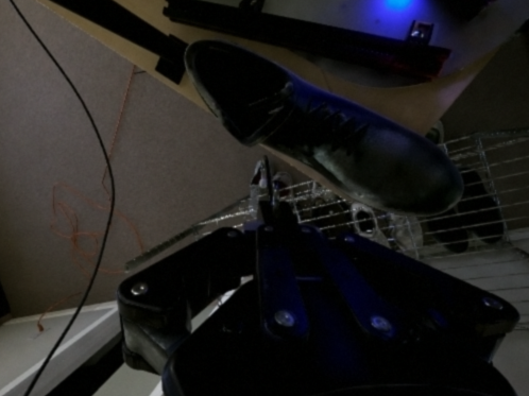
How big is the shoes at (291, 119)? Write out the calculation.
Real size ≈ 28.9 cm
Edges: (185, 66), (457, 202)
Size in the image = √((457 - 185)² + (202 - 66)²) = 304 px
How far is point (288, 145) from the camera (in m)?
0.247
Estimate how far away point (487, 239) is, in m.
0.842
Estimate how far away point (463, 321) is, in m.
0.075
